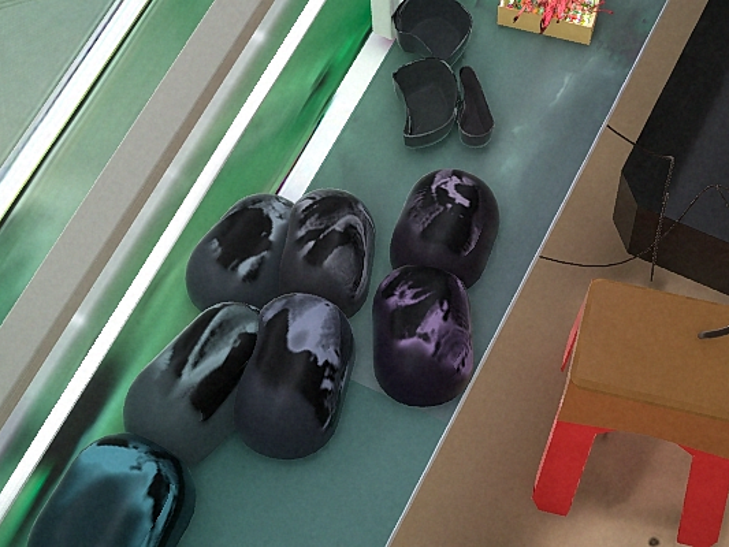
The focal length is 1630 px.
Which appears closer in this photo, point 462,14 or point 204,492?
point 204,492

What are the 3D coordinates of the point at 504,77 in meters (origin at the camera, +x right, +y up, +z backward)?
(0.241, 0.339, -2.817)

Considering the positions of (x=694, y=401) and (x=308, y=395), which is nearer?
(x=308, y=395)

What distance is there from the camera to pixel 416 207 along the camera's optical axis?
8.542 ft

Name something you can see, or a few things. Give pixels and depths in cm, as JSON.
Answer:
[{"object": "black open housing", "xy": [439, 95], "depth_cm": 280.3}, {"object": "stool", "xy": [698, 382], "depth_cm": 283.2}, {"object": "black domed cover", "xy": [204, 358], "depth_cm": 246.7}]

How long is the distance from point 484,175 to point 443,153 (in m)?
0.08

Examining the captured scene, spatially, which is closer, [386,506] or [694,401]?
[386,506]

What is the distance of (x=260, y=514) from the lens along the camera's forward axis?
2484mm

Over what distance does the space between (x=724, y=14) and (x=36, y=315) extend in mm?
2315

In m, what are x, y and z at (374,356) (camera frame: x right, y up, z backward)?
(0.015, -0.130, -2.561)

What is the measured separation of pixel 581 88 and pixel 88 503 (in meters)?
1.10

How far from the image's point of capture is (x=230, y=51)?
1.59 metres

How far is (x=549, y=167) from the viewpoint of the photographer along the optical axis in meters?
2.73

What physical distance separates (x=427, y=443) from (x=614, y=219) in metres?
1.09

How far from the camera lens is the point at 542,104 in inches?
109.80

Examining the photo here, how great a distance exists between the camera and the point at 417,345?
250.4 cm

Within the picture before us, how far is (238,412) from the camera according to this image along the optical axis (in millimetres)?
2487

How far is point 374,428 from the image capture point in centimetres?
253.9
